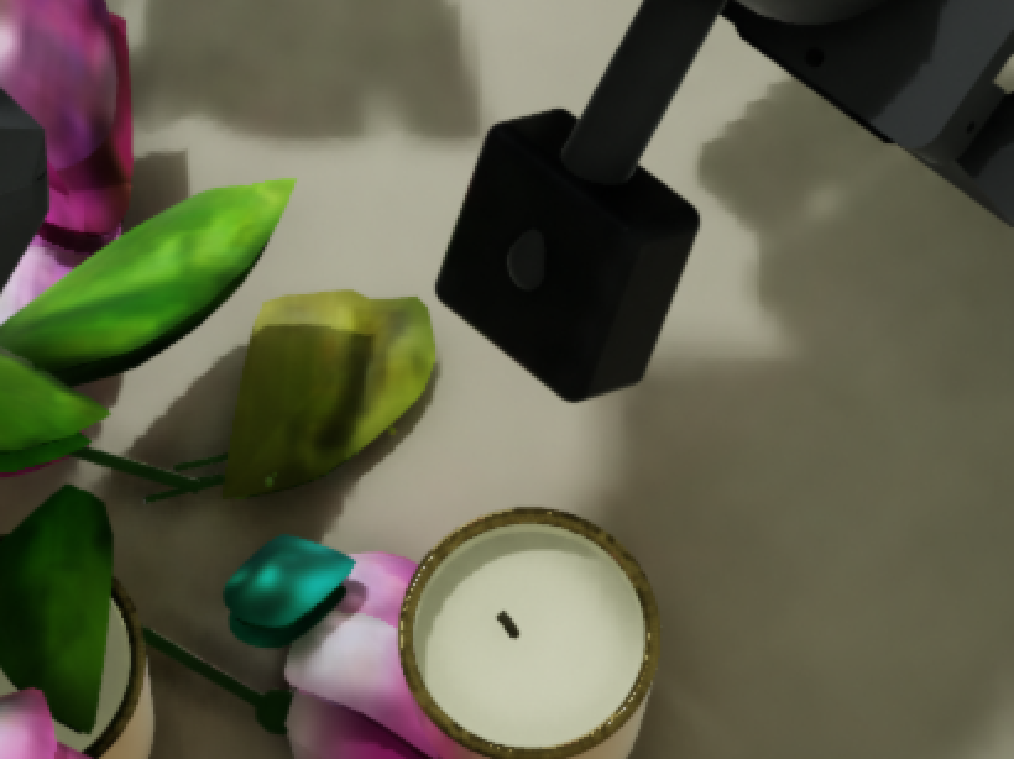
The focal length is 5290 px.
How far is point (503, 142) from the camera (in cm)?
101.1
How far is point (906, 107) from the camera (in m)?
0.99
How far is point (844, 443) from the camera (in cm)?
111.9
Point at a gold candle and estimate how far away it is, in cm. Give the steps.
Pixel: (565, 651)
Edge pixels: (398, 653), (660, 653)
Size in the image = 660 - 398 = 262 px
Physical size ~ 5.2 cm
Distance from the camera = focal length * physical size / size in the image = 5290 * 5.2 / 262 = 105.0 cm
